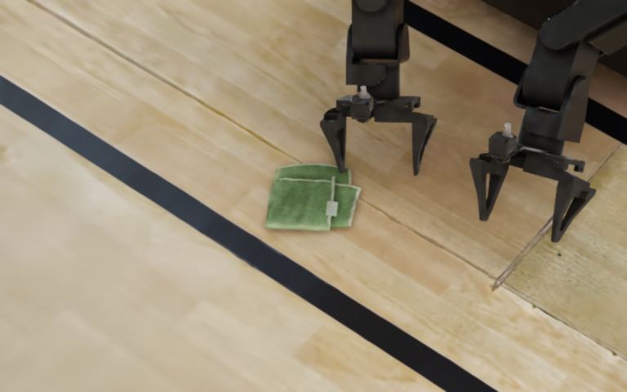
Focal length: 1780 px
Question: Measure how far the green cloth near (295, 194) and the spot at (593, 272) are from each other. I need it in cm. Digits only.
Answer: 40

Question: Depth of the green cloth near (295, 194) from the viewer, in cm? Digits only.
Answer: 238

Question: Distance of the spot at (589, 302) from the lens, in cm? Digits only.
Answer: 227

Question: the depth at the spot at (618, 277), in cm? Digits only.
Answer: 229

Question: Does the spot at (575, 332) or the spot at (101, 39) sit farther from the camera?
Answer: spot at (101, 39)

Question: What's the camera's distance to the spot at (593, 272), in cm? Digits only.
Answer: 229

